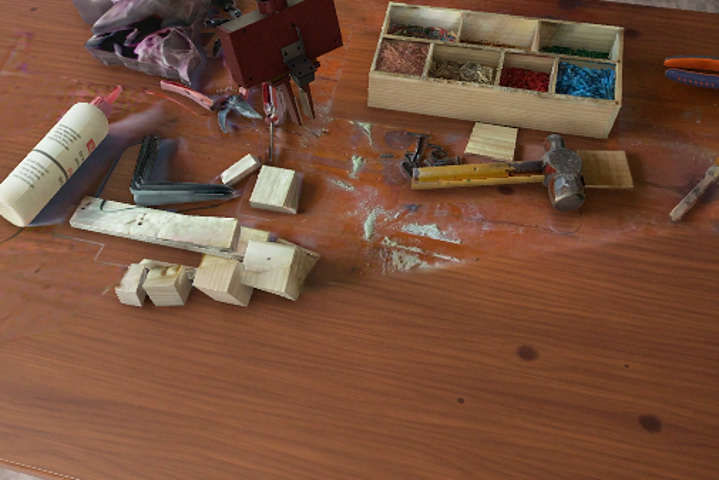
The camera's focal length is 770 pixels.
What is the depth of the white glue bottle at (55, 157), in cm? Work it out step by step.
True size ≈ 19.0 cm
Edge pixels: (4, 216), (99, 108)
Size in the image = √((99 − 4)² + (216 − 108)²) = 144 px
Distance = focal length × true size / size in the image = 770 × 19.0 / 144 = 101.6 cm
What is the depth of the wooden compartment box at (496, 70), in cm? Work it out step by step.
True size ≈ 15.6 cm
Edge pixels: (491, 123), (503, 14)
Size in the image = √((503 − 491)² + (123 − 14)²) = 110 px
Distance = focal length × true size / size in the image = 770 × 15.6 / 110 = 109.2 cm
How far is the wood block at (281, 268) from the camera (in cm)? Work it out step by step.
True size ≈ 7.9 cm
Edge pixels: (245, 257), (307, 277)
Size in the image = √((307 − 245)² + (277 − 257)²) = 65 px
Distance = focal length × true size / size in the image = 770 × 7.9 / 65 = 93.6 cm
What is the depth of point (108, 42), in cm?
112.1
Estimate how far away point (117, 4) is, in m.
1.13
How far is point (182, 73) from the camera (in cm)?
110.4
